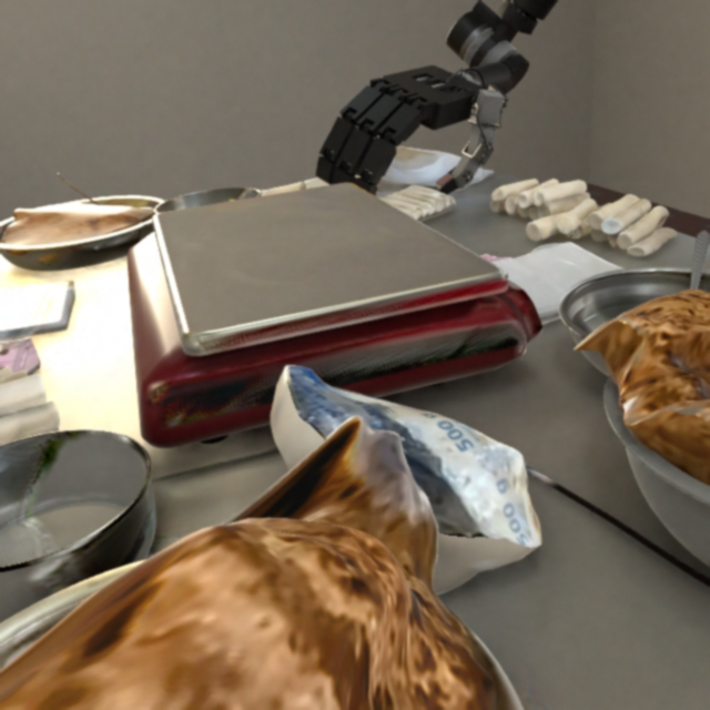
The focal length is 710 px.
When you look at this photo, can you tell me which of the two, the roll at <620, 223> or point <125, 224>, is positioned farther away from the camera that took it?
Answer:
point <125, 224>
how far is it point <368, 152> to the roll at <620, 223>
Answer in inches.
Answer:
13.7
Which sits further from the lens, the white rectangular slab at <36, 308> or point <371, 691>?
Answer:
white rectangular slab at <36, 308>
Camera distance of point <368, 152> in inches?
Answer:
37.4
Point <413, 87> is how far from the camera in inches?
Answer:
39.3
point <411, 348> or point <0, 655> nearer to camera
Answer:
point <0, 655>
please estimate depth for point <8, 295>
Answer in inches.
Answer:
32.4
